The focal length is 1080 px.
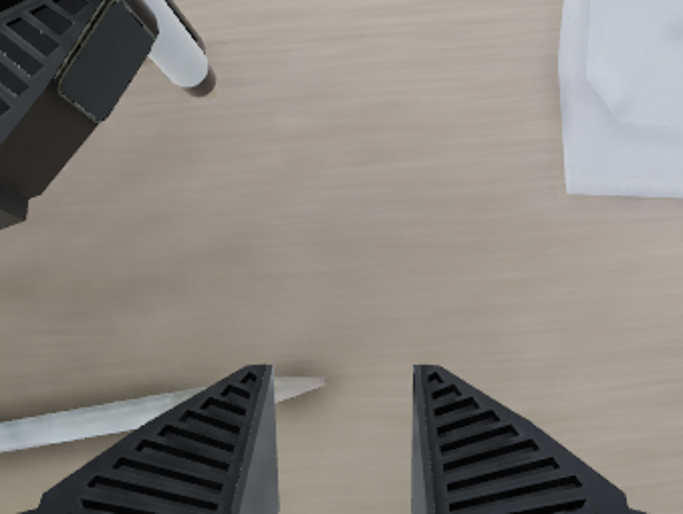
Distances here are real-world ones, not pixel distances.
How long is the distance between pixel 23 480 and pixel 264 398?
8.03 inches

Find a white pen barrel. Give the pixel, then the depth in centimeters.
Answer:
[174,41], 24.6 centimeters

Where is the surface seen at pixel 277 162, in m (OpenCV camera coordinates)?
(-0.020, -0.029, 0.343)

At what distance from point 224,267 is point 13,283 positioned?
0.226ft

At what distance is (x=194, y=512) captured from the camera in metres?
0.13

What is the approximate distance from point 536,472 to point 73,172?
0.798ft

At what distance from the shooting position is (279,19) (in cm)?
35.0

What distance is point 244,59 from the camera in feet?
1.15

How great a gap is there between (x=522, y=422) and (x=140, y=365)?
20.7 cm

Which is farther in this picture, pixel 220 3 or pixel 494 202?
pixel 220 3

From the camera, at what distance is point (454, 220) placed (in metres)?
0.33

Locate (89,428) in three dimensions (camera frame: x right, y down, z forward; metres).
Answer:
(-0.076, 0.052, 0.329)

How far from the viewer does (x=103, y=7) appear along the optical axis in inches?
8.05

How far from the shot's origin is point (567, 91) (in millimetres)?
332

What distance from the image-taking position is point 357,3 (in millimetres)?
347

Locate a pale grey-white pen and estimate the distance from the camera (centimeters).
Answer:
[67,432], 33.0 centimeters

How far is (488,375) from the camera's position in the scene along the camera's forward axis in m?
0.32
